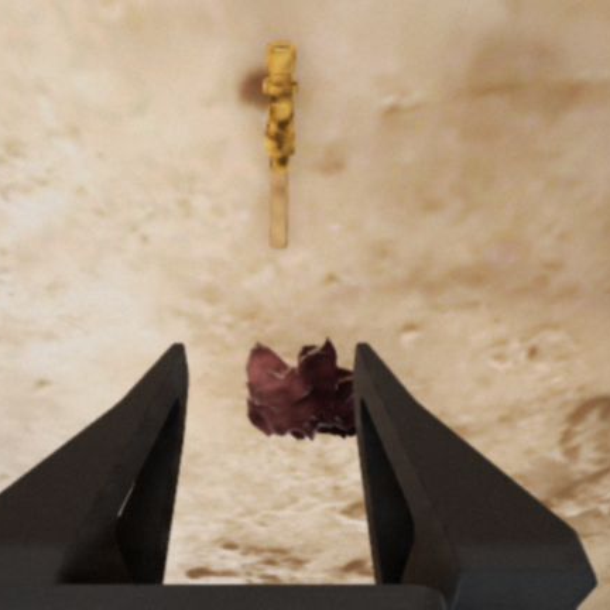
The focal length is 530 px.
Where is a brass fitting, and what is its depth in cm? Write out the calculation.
Location: (278, 132)
Endpoints: (280, 41), (280, 249)
Apparent span = 249 - 41 = 208 px
Actual span ≈ 10.9 cm
Distance from the camera = focal length * actual span / apparent span = 530 * 10.9 / 208 = 27.8 cm
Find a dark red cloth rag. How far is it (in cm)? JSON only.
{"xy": [325, 391], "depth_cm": 35.1}
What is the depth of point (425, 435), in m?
0.100
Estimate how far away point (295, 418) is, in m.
0.360
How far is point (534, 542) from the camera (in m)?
0.074
